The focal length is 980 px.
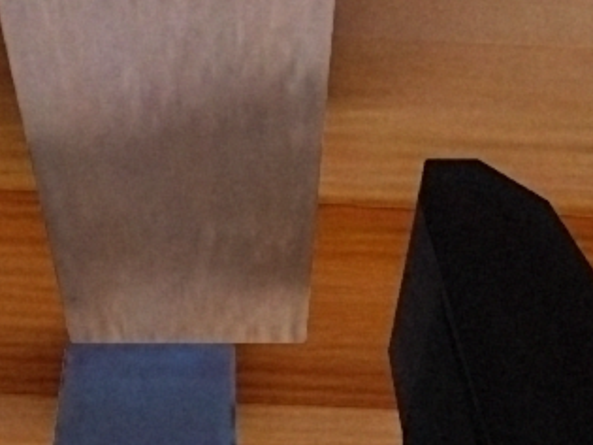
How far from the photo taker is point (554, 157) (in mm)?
142

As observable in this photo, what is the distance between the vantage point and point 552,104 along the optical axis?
5.28 inches

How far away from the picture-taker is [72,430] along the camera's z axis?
0.160 m

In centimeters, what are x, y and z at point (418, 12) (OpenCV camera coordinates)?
(1.5, -2.6, 12.1)

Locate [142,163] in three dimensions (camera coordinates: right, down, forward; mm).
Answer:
(-15, -6, 96)

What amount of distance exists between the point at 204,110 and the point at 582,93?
0.206ft

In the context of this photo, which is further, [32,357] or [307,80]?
[32,357]

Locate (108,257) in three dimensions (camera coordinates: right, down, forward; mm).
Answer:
(-21, 4, 107)

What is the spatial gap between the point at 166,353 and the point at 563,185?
0.071 m

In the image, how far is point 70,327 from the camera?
0.117 meters

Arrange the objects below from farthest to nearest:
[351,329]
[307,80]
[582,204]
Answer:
[351,329] > [582,204] > [307,80]

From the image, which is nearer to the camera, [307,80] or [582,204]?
[307,80]

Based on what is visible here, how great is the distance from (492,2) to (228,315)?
0.050m

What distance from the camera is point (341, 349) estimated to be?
0.178 metres

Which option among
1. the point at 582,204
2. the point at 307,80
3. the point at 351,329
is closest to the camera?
the point at 307,80

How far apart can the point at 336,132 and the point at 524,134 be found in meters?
0.026

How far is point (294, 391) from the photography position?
0.618 feet

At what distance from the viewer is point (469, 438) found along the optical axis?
7.6 centimetres

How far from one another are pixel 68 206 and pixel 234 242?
18mm

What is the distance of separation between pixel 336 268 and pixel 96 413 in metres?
0.046

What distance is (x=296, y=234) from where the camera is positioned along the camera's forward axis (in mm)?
106

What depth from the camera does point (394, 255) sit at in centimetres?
15.8

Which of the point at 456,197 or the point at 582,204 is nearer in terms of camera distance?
the point at 456,197
